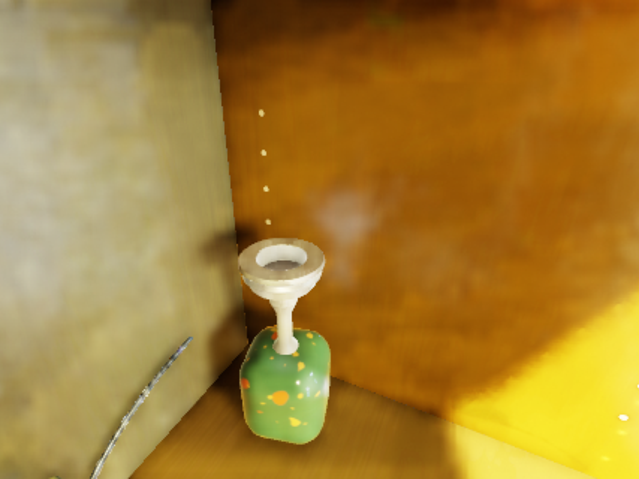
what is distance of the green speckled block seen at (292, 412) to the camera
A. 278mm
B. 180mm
A.
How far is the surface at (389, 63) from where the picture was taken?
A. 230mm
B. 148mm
A.
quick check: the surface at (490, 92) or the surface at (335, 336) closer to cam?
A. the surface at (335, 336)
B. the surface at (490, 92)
B.
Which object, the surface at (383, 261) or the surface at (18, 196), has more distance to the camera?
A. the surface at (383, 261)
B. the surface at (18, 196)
A.
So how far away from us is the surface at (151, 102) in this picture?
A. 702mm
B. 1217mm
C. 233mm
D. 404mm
C.
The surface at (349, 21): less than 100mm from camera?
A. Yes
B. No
B.
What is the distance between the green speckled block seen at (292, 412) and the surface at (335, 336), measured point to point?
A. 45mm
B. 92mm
B.
